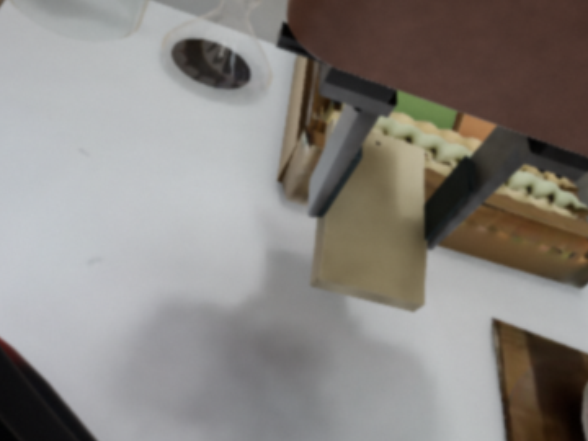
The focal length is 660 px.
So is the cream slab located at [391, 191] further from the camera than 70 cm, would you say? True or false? false
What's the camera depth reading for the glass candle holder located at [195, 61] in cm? about 44.6 cm
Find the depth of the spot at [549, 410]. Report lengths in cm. about 35.6 cm
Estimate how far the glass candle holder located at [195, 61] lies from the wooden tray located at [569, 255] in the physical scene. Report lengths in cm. about 28.1 cm
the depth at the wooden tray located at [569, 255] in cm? about 43.0 cm
